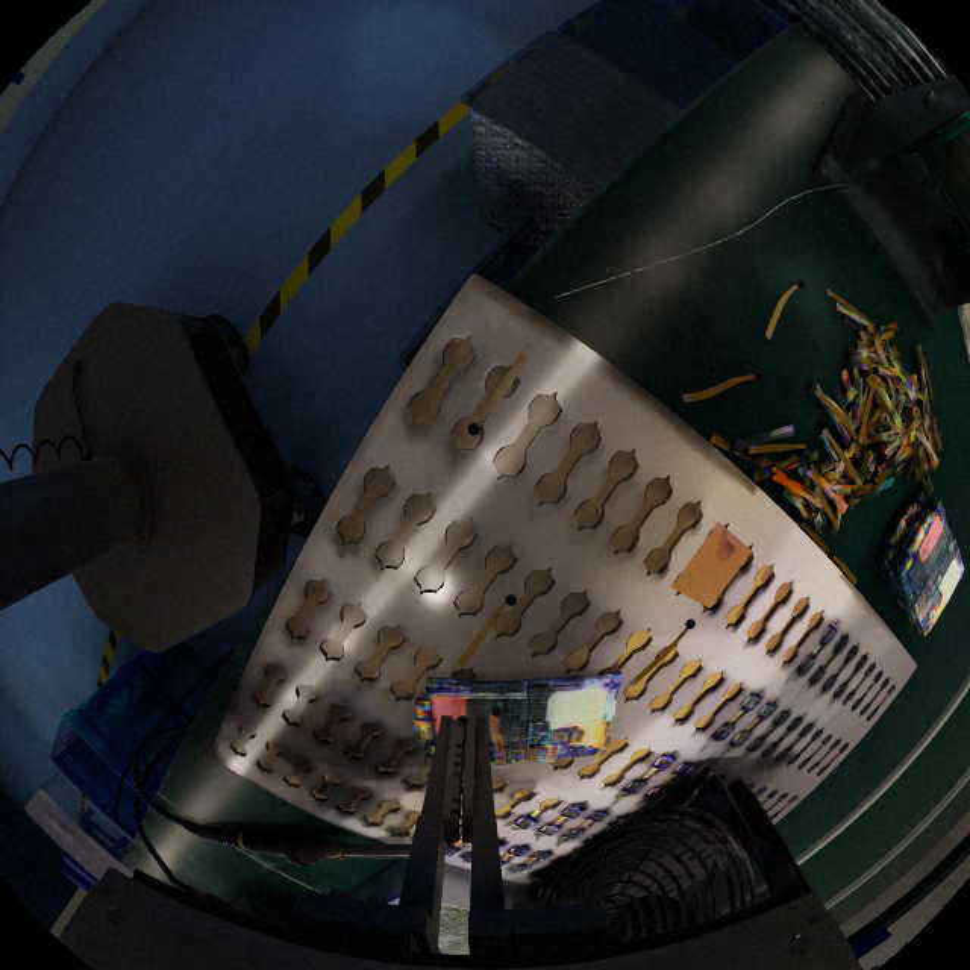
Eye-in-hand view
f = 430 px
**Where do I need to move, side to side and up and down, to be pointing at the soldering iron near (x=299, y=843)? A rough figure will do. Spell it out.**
Left four inches, down five inches

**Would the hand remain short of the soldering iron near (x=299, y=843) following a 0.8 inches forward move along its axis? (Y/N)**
N

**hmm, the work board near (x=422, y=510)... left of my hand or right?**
Left

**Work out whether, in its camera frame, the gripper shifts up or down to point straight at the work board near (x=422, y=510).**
Up

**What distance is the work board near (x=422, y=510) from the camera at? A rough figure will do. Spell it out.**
Five inches

